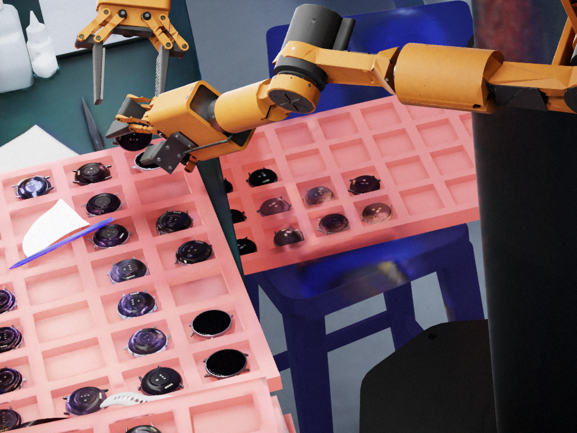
what is distance of the spot at (469, 242) to the camera
A: 0.3 m
B: 1.2 m
C: 2.5 m
D: 0.6 m
C
Estimate the distance from the camera to the blue stool at (374, 273).
A: 1.1 m
B: 0.5 m
C: 5.2 m
D: 2.4 m
D
What is the depth value of the spot at (155, 161)?
A: 1.9 m
B: 4.0 m
A
The spot at (308, 46) or the spot at (344, 164): which one is nearer the camera?
A: the spot at (308, 46)
B: the spot at (344, 164)
A
Which of the white tissue at (63, 217) and the spot at (470, 250) is the camera farther from?
A: the spot at (470, 250)
B: the white tissue at (63, 217)
A
Can you tell how far the spot at (526, 47) is from the camera?
A: 1.9 m
B: 2.9 m
C: 4.6 m
A
